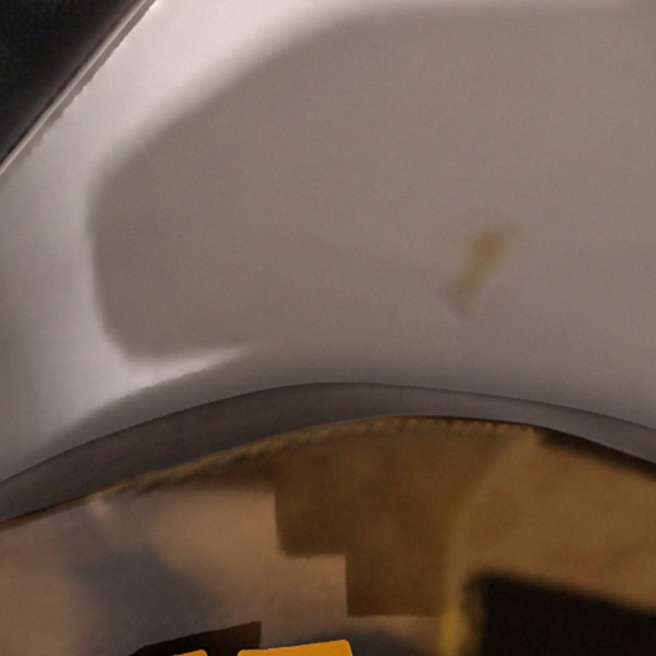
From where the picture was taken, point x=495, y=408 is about 13.5 cm away.
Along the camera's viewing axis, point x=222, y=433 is 13.0 cm out.
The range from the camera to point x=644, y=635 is 12.7 cm.
